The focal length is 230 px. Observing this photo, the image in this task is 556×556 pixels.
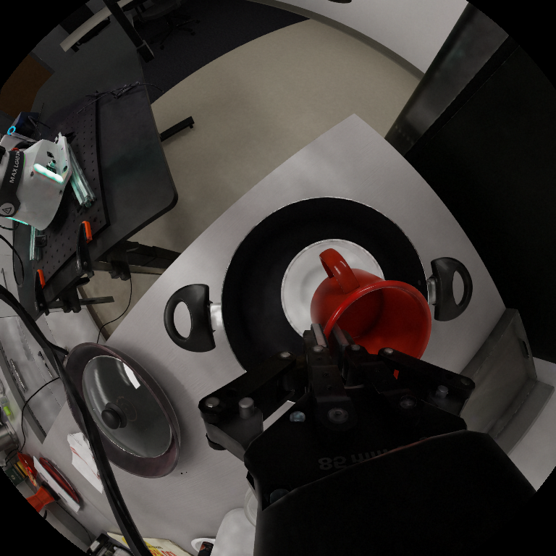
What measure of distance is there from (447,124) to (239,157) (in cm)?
126.4

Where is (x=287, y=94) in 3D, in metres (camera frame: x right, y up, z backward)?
(0.070, 1.316, -1.294)

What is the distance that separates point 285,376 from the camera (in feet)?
0.36

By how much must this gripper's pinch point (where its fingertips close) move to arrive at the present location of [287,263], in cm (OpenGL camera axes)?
(-1.8, 6.4, -18.2)

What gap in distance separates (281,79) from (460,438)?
1991 mm

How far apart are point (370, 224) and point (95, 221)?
0.45m

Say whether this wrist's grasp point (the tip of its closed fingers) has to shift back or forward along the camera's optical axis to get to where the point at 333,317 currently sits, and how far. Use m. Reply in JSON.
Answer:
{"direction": "back", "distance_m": 0.024}

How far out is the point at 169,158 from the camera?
132.8 cm

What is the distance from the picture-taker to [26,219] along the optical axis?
241 millimetres

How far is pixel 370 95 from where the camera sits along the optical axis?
49.66 inches

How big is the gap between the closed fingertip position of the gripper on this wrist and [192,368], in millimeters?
283

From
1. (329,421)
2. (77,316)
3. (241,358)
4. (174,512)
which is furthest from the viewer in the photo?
(77,316)

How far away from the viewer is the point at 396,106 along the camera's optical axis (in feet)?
4.10

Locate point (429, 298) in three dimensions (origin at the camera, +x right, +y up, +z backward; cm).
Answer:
(18.6, -2.5, -24.1)

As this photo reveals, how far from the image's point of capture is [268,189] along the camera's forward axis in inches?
13.99

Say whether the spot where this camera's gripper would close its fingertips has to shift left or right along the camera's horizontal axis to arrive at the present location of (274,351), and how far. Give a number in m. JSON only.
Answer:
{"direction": "left", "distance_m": 0.039}

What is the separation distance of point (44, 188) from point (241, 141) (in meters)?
1.29

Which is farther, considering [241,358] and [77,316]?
[77,316]

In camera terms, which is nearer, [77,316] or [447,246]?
[447,246]

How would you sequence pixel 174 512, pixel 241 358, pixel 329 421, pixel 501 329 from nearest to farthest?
1. pixel 329 421
2. pixel 241 358
3. pixel 501 329
4. pixel 174 512

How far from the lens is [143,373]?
321 mm

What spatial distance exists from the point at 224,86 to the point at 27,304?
184.9 cm

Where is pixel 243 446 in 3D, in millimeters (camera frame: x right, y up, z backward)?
(-12, -58, -64)

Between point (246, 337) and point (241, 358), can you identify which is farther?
point (246, 337)

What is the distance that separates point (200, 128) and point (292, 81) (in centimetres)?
77.7

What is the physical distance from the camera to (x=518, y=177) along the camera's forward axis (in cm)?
19.6

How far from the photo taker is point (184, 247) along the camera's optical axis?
4.274 feet
